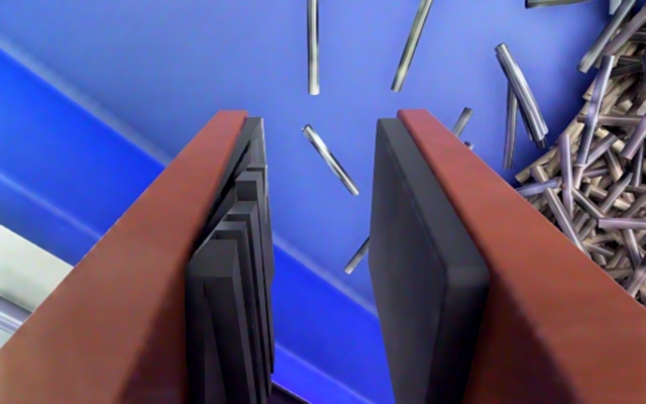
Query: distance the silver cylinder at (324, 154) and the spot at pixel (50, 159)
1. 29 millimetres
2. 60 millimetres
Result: 2. 60 millimetres
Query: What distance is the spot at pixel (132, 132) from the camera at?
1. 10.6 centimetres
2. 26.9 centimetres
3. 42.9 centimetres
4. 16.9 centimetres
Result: 1. 10.6 centimetres
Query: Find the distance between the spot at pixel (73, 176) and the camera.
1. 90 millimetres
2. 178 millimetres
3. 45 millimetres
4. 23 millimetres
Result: 1. 90 millimetres
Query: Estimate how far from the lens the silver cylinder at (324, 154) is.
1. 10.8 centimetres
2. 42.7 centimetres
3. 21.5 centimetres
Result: 1. 10.8 centimetres
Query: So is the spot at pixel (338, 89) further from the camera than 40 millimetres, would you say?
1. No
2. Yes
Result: 2. Yes
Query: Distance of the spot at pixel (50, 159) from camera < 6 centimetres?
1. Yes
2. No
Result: 2. No
